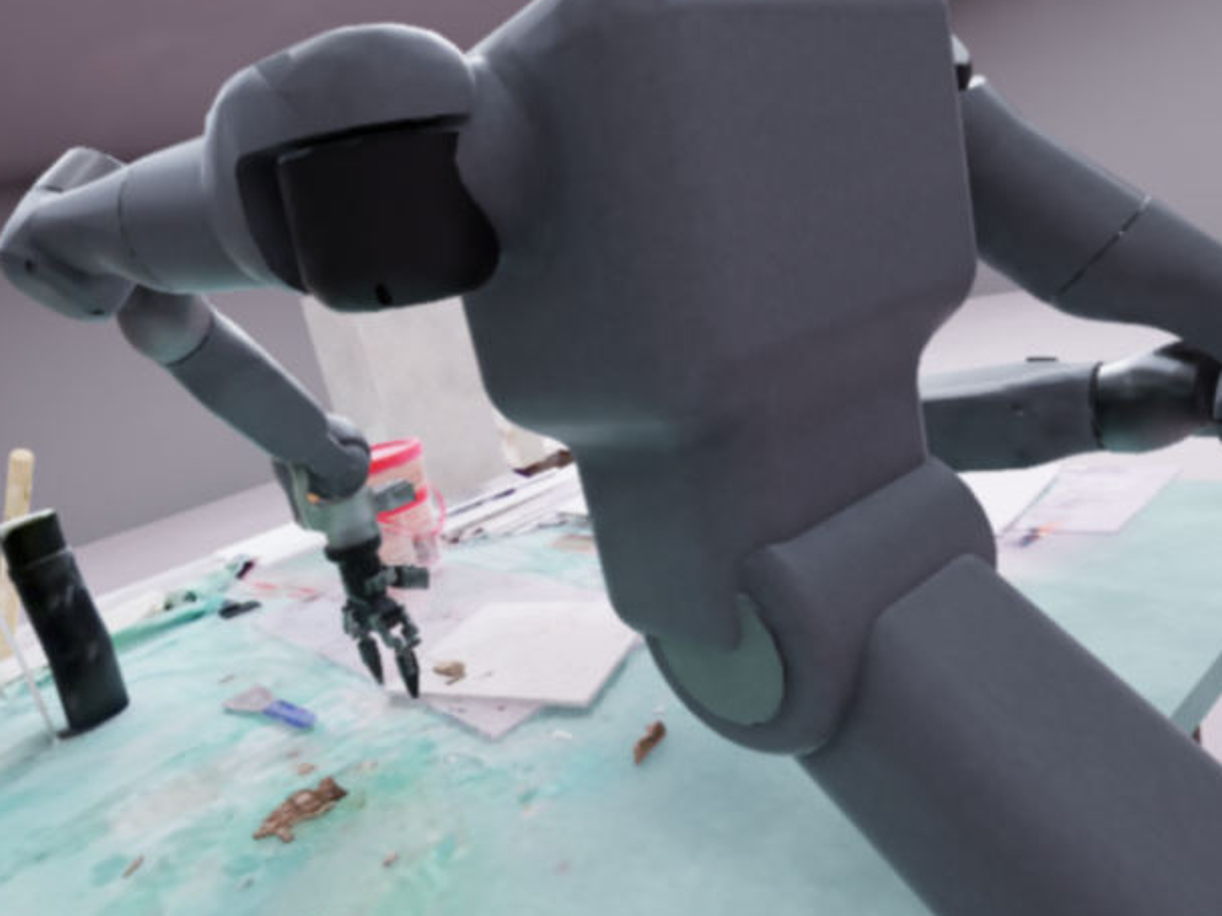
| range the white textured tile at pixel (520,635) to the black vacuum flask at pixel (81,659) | 673 mm. |
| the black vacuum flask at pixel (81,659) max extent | 334 mm. |
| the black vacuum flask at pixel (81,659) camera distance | 1221 mm. |
